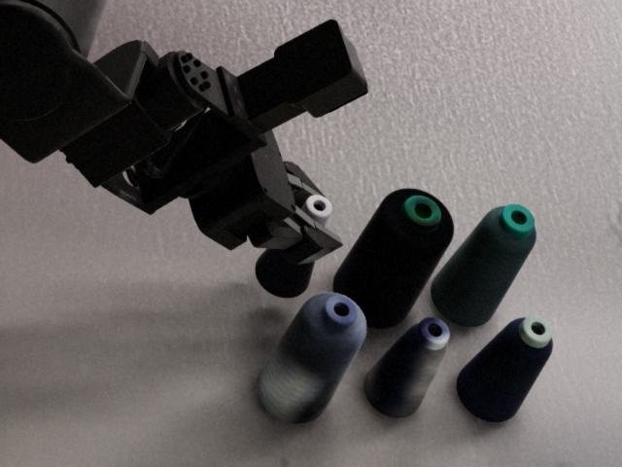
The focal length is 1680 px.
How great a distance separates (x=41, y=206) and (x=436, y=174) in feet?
1.116

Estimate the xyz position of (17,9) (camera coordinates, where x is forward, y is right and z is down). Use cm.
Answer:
(92.9, -16.2, -12.4)

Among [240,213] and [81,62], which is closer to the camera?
[81,62]

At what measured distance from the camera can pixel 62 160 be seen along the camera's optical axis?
1287 millimetres

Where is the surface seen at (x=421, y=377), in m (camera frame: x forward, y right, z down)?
(1.207, 0.079, 0.104)

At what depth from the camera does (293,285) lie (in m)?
1.237

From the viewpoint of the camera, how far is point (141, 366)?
3.943ft

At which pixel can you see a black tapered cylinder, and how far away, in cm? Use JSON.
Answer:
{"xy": [413, 244], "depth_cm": 120.8}

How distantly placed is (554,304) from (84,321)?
390 millimetres

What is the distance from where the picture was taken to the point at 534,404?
1293 mm

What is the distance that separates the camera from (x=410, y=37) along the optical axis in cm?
148.6

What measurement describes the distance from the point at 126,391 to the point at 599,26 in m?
0.635

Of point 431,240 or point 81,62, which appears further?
point 431,240

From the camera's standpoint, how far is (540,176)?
143.7 centimetres

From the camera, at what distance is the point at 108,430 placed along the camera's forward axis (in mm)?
1163

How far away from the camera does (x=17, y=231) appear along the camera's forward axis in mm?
1236

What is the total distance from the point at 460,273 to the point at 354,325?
0.528 ft
